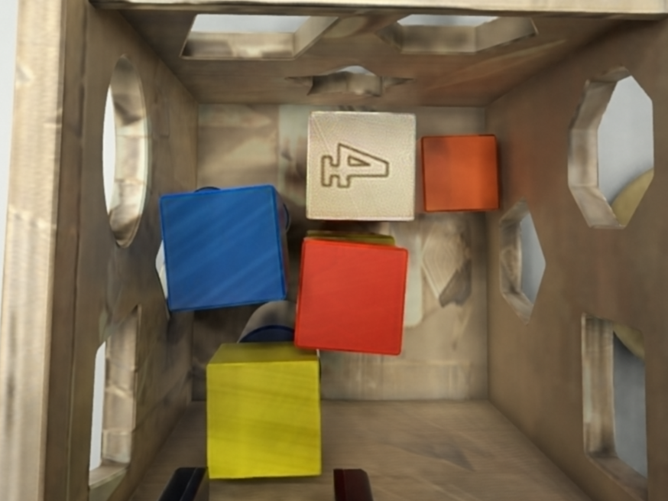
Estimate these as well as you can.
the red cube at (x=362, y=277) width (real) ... 2.9 cm
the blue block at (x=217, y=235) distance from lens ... 14.2 cm
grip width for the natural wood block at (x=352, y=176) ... 2.9 cm
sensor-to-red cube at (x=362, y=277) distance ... 15.5 cm
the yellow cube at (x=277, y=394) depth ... 15.1 cm
